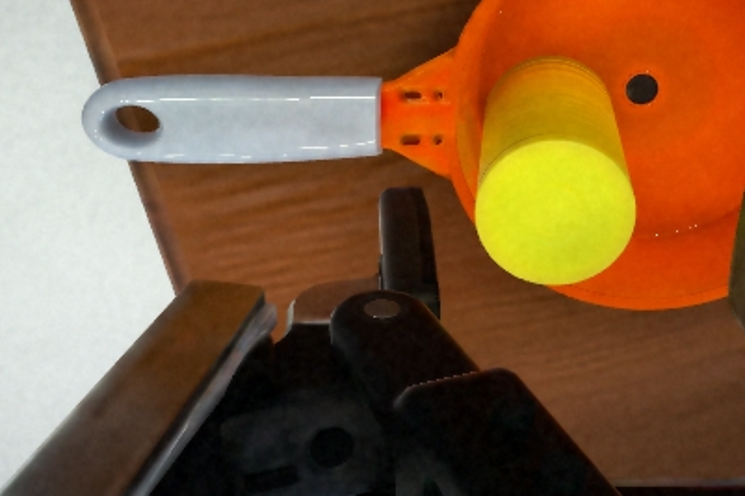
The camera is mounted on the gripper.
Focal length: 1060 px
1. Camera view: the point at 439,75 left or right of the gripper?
Pretty sure it's left.
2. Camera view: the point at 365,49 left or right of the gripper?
Pretty sure it's left.
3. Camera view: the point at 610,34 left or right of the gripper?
Pretty sure it's right.
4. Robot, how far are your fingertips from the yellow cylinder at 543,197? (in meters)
Roughly 0.028m.
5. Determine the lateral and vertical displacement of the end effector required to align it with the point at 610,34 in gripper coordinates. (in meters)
Go 0.022m to the right and 0.012m up.
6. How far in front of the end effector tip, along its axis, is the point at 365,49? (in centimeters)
Looks like 9.0cm.
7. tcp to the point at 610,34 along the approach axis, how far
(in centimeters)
The point at 610,34: 8.5cm.
